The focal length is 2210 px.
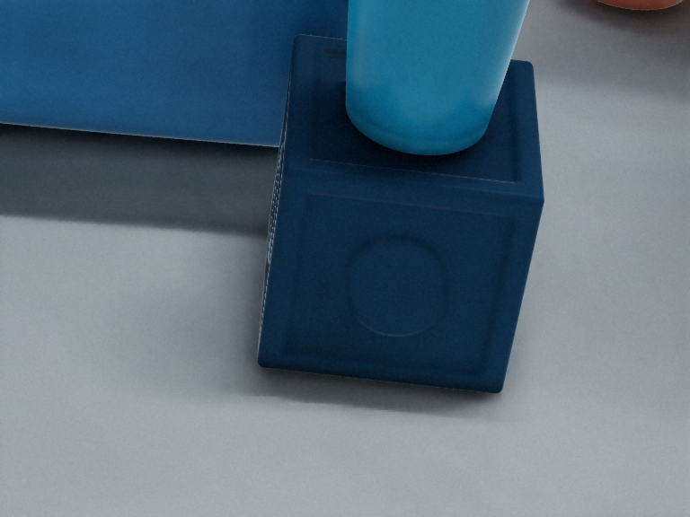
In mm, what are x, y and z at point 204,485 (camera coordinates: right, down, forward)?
(-29, 46, 452)

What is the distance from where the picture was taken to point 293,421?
0.471m

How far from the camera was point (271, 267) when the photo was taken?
46.7cm

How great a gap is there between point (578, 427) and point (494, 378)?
21mm

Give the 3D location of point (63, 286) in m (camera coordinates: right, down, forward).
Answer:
(-0.063, 0.006, 0.496)

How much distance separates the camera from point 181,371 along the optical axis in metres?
0.479

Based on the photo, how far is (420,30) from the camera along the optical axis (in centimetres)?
43.9

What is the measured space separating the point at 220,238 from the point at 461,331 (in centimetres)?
7.1

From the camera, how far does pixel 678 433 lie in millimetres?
484

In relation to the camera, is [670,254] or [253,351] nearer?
[253,351]

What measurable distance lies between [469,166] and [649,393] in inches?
2.83

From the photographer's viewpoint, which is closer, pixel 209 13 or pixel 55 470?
pixel 55 470

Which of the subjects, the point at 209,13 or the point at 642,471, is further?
the point at 209,13

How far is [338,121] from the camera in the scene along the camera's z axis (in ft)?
1.541

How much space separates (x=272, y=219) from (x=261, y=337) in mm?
32

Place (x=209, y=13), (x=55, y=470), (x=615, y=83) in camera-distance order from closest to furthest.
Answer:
1. (x=55, y=470)
2. (x=209, y=13)
3. (x=615, y=83)

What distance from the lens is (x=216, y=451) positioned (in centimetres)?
46.1

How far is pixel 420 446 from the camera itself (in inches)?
18.50

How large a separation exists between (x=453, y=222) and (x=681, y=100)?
153 mm

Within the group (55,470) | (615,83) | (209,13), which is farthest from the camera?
(615,83)

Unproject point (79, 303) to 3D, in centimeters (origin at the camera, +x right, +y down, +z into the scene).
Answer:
(-5.9, 1.0, 49.3)

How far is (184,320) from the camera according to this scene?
19.39 inches

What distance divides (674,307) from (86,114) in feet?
0.487
